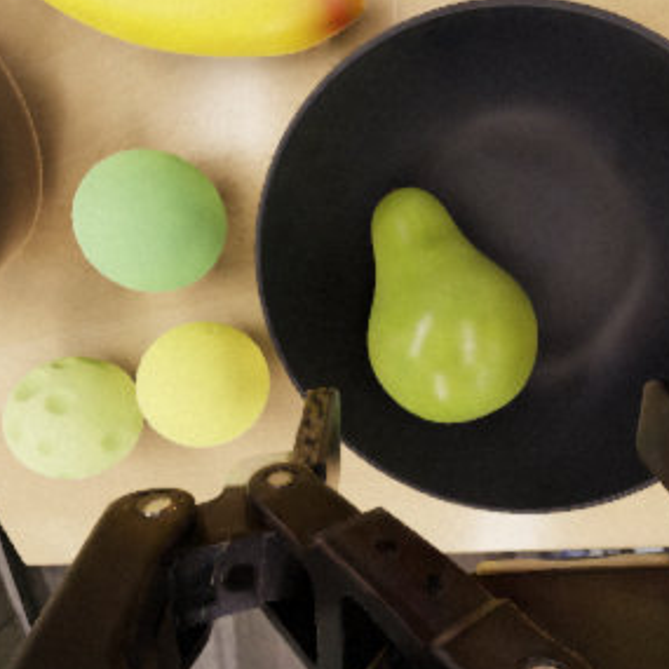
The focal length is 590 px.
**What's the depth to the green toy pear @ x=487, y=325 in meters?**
0.203

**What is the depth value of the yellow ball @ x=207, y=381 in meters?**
0.258

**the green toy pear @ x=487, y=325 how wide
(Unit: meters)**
0.059

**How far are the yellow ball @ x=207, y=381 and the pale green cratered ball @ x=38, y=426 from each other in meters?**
0.098

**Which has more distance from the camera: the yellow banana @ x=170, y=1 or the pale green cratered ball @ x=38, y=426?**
pale green cratered ball

